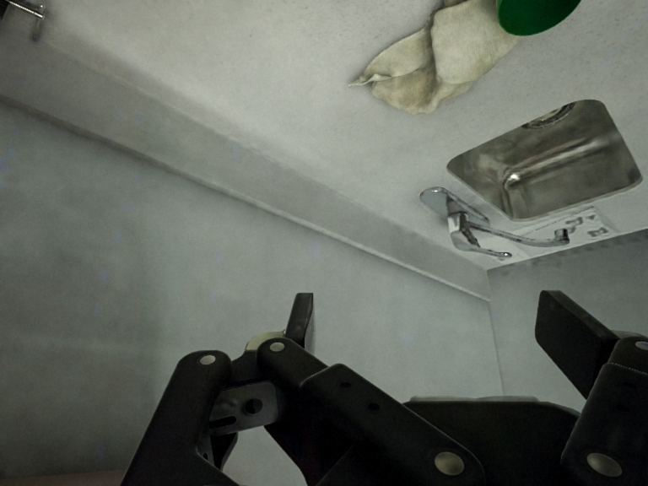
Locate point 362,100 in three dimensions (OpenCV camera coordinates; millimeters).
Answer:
(58, -217, 612)

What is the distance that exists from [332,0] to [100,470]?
585 mm

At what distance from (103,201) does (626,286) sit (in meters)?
1.494

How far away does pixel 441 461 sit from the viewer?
69 millimetres

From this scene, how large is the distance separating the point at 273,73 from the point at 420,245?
0.634 meters

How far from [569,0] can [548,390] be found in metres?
1.105

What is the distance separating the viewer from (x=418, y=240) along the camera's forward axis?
1.052 m

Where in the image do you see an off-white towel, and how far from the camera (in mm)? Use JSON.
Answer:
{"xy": [418, 84], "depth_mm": 561}

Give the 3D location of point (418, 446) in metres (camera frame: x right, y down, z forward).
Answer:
(0.017, 0.037, 0.072)

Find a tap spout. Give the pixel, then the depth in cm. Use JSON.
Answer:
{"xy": [559, 240], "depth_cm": 74.0}

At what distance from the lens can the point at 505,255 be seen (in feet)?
2.647

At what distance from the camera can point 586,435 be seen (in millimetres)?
74

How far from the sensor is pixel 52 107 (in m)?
0.497

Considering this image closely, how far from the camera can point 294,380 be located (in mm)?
98

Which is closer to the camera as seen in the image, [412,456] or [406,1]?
[412,456]

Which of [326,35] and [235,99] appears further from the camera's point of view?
[235,99]

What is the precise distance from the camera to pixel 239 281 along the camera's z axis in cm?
63.4

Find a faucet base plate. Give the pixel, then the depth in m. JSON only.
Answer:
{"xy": [451, 206], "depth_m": 0.881}

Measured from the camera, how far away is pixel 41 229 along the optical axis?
1.518 ft

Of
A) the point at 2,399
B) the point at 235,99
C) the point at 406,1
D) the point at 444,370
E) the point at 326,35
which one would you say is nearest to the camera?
the point at 2,399

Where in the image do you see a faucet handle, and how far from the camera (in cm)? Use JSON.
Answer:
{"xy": [469, 242], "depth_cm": 86.0}
